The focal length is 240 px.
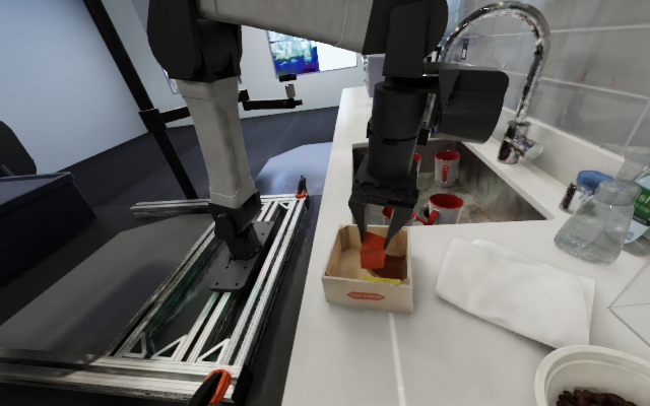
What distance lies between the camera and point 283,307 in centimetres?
44.5

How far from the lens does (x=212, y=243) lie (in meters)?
0.593

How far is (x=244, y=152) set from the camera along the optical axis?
0.394 m

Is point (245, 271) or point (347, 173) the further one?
point (347, 173)

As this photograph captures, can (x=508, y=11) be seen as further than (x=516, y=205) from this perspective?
No

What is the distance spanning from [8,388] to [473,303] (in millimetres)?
741

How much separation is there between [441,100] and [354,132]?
0.930m

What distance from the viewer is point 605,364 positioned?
0.244 m

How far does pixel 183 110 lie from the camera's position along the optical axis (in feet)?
2.373

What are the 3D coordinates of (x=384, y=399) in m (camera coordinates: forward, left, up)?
(0.280, -0.069, -0.228)

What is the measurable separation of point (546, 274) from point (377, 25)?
40.9 centimetres

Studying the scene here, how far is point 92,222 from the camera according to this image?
2.690 ft

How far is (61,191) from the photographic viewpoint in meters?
0.747

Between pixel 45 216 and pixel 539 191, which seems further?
pixel 45 216

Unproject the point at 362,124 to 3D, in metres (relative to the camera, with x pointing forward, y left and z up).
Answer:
(1.225, -0.188, 0.400)

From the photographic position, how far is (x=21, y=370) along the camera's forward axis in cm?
37.2

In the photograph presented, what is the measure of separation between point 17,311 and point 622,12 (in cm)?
135.1
